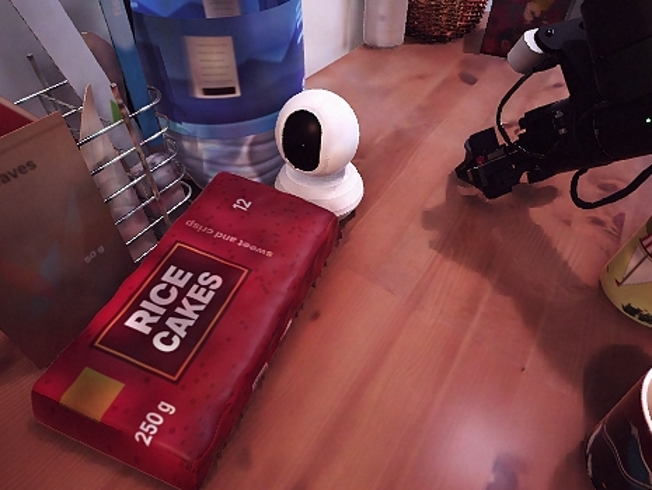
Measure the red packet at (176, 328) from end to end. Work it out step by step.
Physical span ~ 22.5 cm
Endpoints: (106, 454), (259, 182)
Apparent span = sqrt((259 - 106)**2 + (454 - 182)**2) = 312 px
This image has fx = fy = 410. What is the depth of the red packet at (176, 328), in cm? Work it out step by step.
Distance from the camera = focal length * physical span / apparent span = 410 * 22.5 / 312 = 29.6 cm
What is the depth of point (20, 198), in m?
0.23
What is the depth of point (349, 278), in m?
0.36
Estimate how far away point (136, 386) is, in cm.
25.2
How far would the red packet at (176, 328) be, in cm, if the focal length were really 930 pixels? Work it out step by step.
Distance from the camera = focal length * physical span / apparent span = 930 * 22.5 / 312 = 67.1 cm
